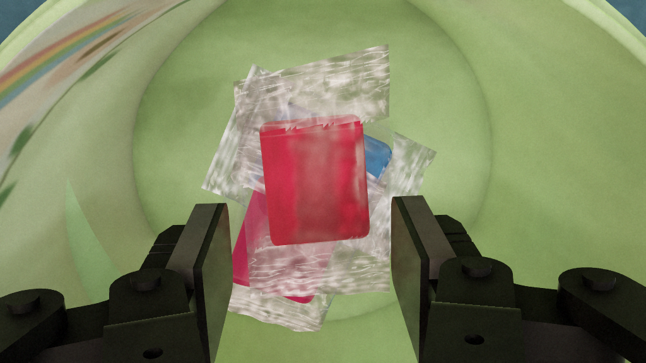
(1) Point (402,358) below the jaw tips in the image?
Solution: yes
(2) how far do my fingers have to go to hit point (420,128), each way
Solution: 3.6 centimetres right, 1.0 centimetres up, 7.1 centimetres forward
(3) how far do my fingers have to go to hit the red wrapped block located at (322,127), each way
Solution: 0.4 centimetres right, 1.7 centimetres up, 4.6 centimetres forward
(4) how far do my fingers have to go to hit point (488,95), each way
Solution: 5.6 centimetres right, 2.2 centimetres up, 6.4 centimetres forward
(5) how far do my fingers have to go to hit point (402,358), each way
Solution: 2.8 centimetres right, 5.5 centimetres down, 3.9 centimetres forward
